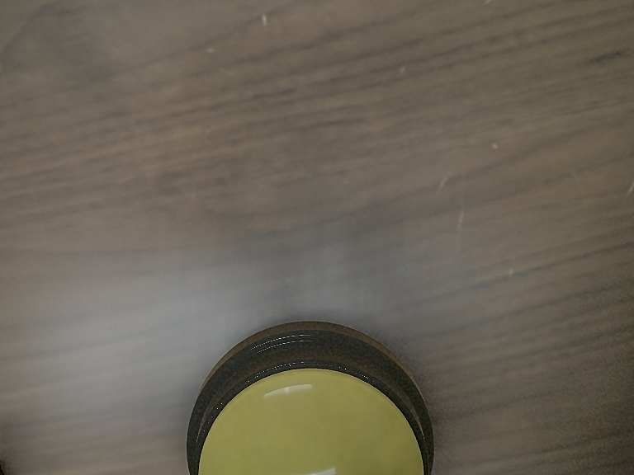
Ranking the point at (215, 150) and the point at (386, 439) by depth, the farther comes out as the point at (215, 150).
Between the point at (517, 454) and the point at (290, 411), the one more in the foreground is the point at (290, 411).
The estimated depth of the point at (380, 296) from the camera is 0.185 m.
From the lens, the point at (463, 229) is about 0.184 m away.
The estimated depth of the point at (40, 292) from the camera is 0.182 m.
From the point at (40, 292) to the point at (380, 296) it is 0.127 m.
